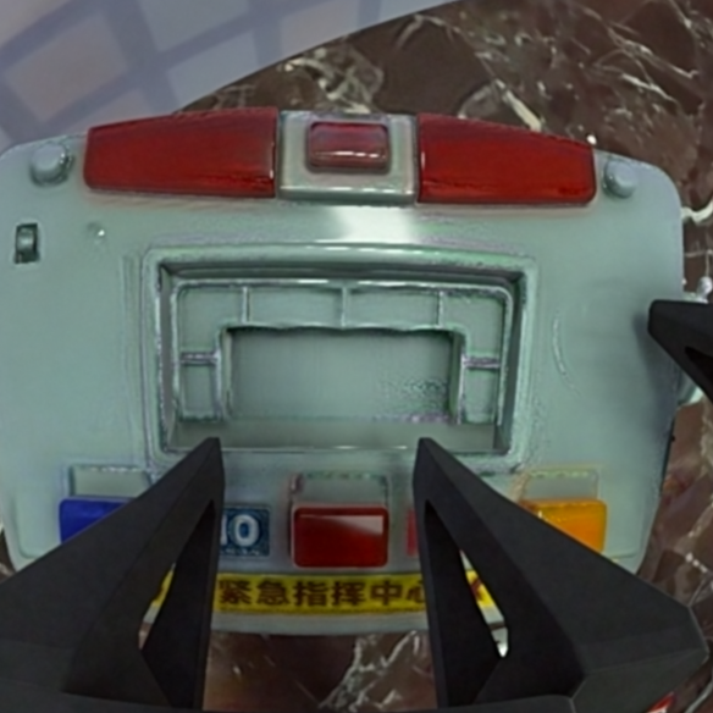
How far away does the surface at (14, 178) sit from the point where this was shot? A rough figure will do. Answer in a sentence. The surface at (14, 178) has a depth from the camera of 13cm.
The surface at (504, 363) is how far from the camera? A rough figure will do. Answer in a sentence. From the viewpoint of this photo, the surface at (504, 363) is 15cm away.
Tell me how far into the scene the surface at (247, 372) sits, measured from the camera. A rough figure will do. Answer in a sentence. Seen from the camera, the surface at (247, 372) lies at a depth of 16cm.
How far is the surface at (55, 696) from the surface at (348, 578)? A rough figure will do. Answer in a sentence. From the surface at (55, 696) to the surface at (348, 578) it is 13cm.
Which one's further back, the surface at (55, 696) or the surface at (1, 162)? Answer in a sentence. Of the surface at (55, 696) and the surface at (1, 162), the more distant from the viewpoint is the surface at (1, 162).
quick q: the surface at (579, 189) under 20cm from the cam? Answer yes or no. yes
